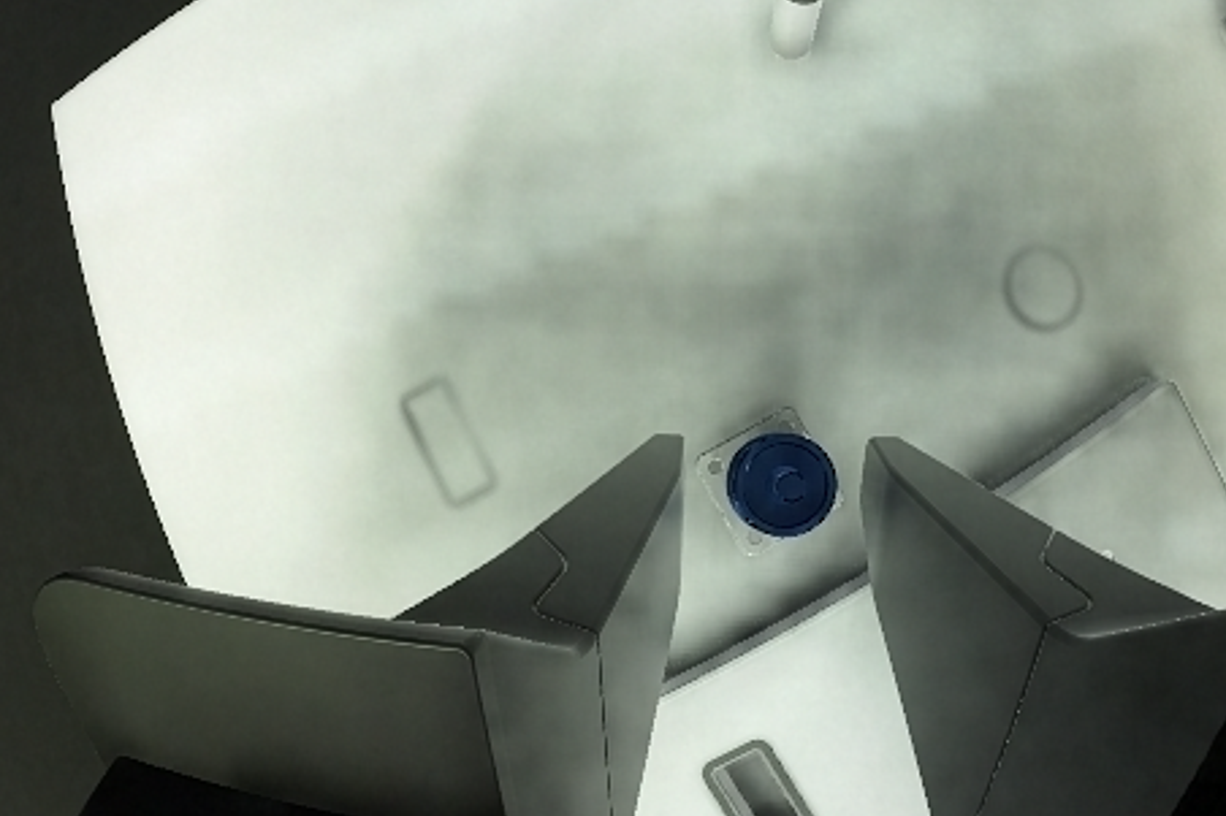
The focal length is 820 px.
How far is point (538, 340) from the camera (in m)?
0.131
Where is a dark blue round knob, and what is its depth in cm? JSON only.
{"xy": [796, 483], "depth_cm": 9.4}
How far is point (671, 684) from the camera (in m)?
0.115
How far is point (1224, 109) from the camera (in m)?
0.139
